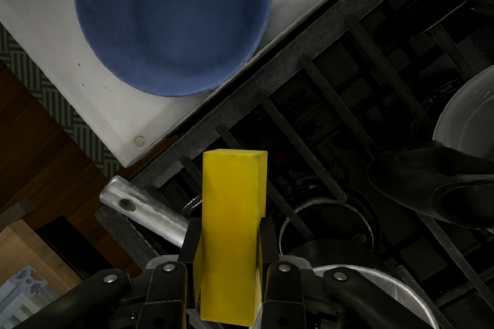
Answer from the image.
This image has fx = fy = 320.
In gripper coordinates, how is the stovetop at pixel (x=297, y=51) offset from the fingertips, in m?
0.055 to the right, 0.094 up, 0.173 forward
